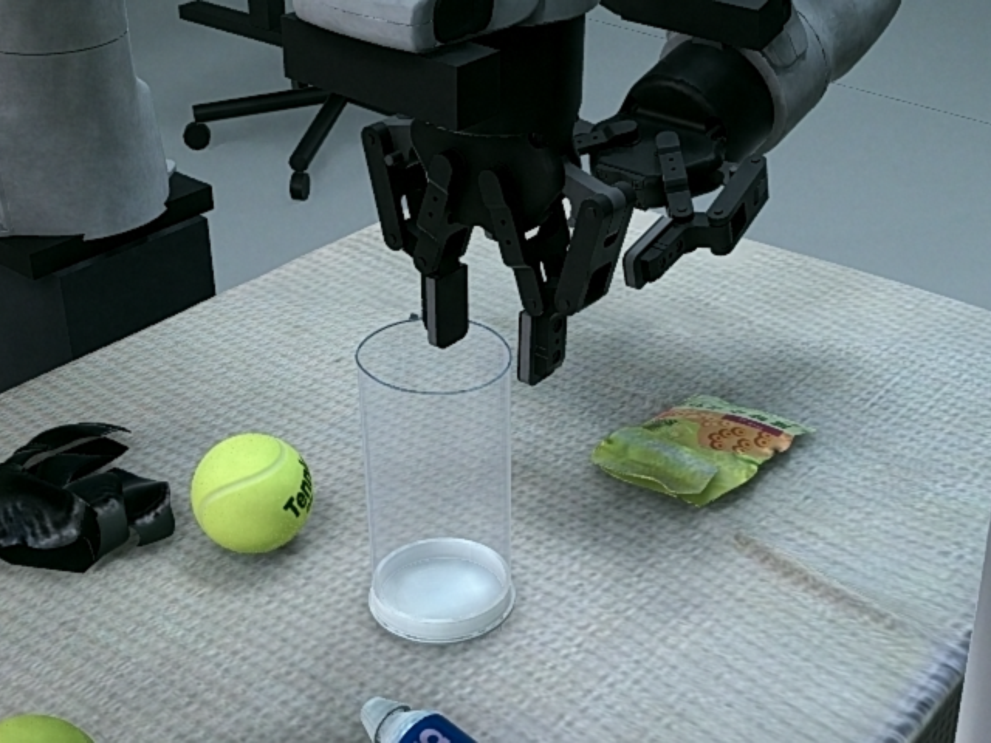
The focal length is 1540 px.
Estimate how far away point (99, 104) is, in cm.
113.7
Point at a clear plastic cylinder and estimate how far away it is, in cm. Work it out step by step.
Pixel: (406, 395)
Endpoints: (365, 479), (510, 478)
Size in pixels = √((510 − 365)² + (479 − 478)²) = 145 px
Real size ≈ 7.1 cm
Depth = focal length × real size / size in pixels = 1540 × 7.1 / 145 = 75.4 cm
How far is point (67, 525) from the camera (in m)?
0.821
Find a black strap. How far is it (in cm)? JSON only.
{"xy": [50, 491], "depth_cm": 82.9}
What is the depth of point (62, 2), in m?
1.090
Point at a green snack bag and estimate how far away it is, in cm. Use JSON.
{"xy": [669, 445], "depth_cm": 91.0}
